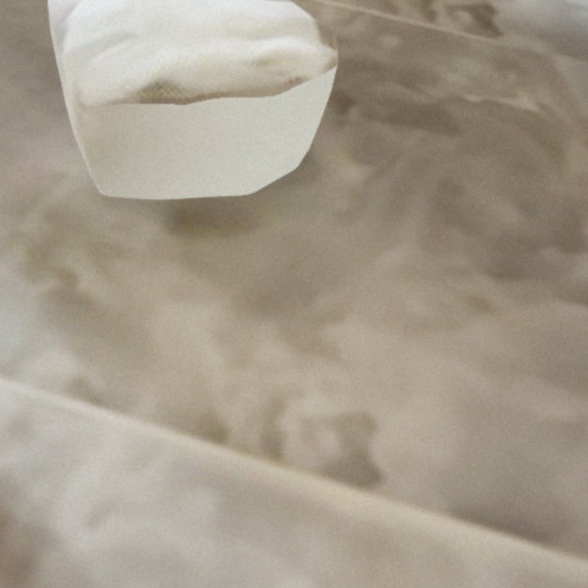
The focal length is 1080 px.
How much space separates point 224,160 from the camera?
62.7 centimetres

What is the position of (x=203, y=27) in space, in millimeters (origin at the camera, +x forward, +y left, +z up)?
(592, 51, 150)

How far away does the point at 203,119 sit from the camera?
1.954 feet

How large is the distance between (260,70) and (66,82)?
4.56 inches

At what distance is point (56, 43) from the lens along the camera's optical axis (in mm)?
625

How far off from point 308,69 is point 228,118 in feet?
0.179

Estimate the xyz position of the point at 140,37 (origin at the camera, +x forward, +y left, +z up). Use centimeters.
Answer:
(58.8, 8.6, 14.4)

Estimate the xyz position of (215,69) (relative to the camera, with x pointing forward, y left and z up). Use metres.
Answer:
(0.591, 0.044, 0.126)

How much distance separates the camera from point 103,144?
1.989 feet

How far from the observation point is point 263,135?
61.4cm

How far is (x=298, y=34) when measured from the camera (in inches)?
24.22

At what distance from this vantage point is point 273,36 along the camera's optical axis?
60.8cm

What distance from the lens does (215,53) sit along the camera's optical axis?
1.940 ft

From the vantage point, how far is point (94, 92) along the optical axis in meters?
0.586
